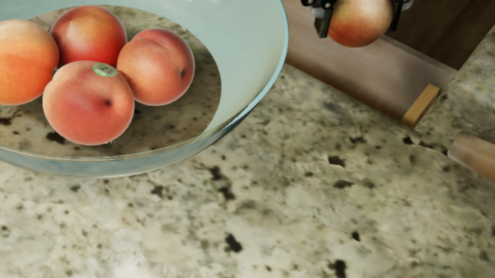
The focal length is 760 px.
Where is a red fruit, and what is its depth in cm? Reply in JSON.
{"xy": [87, 91], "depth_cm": 56.1}
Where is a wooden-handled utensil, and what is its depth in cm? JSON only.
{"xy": [465, 150], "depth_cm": 60.1}
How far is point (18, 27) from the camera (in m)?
0.58
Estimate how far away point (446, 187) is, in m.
0.63
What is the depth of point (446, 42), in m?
2.24
